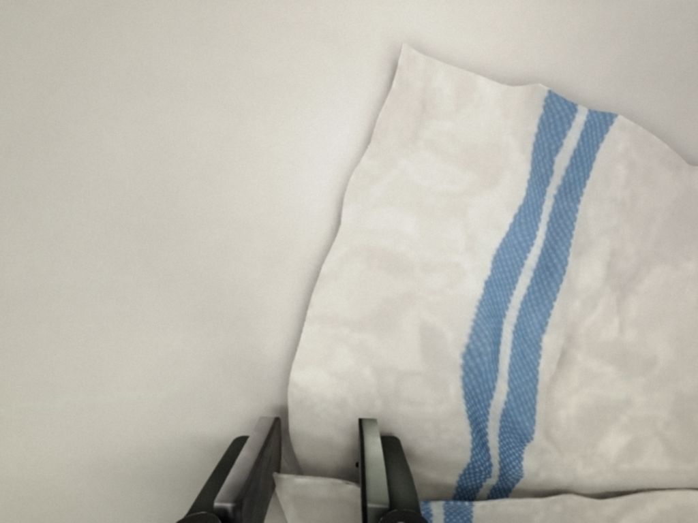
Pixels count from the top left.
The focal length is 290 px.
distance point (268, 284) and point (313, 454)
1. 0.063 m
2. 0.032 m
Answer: 1
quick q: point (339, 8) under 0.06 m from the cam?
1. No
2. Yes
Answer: 1
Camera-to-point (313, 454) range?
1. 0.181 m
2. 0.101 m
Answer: 2
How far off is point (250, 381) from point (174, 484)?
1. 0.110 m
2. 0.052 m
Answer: 2
